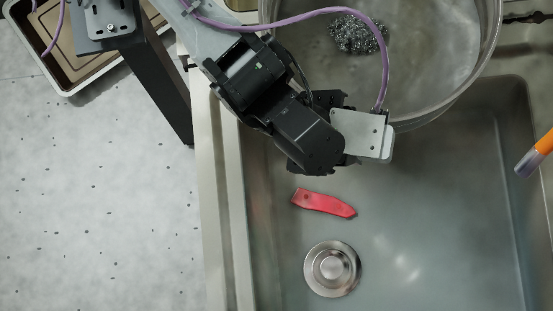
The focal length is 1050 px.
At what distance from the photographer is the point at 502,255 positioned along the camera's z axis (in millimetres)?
1549

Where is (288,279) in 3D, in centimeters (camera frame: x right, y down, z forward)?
(1.8, 18.5, 156.6)

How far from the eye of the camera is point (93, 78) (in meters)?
2.43

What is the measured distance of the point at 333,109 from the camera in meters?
1.24

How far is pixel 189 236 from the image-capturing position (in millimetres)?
2390

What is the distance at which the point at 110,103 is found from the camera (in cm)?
247.6

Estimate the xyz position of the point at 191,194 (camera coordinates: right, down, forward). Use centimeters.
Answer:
(-19.4, 9.0, 241.1)

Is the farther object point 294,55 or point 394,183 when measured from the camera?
point 394,183

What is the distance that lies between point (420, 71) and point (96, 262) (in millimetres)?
1165

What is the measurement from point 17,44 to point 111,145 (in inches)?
13.73

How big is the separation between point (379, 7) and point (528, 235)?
1.279ft

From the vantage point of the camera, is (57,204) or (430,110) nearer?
(430,110)

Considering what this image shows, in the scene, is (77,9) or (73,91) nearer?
(77,9)

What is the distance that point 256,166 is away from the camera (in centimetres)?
155.4

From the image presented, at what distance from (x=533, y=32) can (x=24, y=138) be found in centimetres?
137.9

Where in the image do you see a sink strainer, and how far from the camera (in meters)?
(341, 271), 1.543 meters

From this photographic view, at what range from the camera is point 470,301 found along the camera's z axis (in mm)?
1538

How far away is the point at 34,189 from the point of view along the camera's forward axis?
8.015 feet
